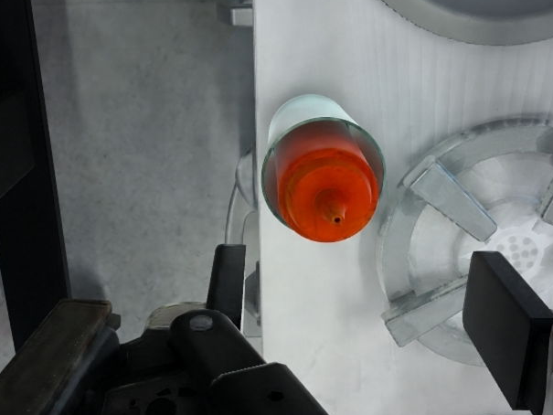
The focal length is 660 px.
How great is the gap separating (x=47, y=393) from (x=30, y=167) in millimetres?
605

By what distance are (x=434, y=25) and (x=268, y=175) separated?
0.104m

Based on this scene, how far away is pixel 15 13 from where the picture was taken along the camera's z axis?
0.629 m

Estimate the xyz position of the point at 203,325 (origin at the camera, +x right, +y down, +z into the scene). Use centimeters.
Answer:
(-1.3, 2.1, 12.0)

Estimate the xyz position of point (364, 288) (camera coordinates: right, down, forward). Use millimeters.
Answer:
(45, 42, 342)

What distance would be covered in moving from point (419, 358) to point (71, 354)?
0.932 ft

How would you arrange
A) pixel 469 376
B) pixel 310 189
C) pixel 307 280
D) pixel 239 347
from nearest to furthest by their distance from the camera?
1. pixel 239 347
2. pixel 310 189
3. pixel 307 280
4. pixel 469 376

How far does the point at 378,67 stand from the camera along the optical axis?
30.2cm

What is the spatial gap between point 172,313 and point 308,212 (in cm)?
9.8

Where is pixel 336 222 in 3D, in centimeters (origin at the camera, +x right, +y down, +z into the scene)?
(1.9, 0.5, 20.7)

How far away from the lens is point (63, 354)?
4.03 inches

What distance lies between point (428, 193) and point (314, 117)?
0.081m

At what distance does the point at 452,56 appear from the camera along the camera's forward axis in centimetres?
30.2

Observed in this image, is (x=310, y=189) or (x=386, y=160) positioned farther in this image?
(x=386, y=160)

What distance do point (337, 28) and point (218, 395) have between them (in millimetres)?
227

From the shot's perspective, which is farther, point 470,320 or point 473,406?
point 473,406

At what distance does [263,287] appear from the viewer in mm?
340

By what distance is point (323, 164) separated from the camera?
0.723 feet

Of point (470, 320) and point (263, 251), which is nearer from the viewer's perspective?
point (470, 320)

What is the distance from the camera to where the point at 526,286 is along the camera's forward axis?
0.147 m

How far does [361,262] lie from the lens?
0.337 meters

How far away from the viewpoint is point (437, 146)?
31.4 centimetres

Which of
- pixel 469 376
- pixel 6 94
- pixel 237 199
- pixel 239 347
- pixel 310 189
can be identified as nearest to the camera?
pixel 239 347
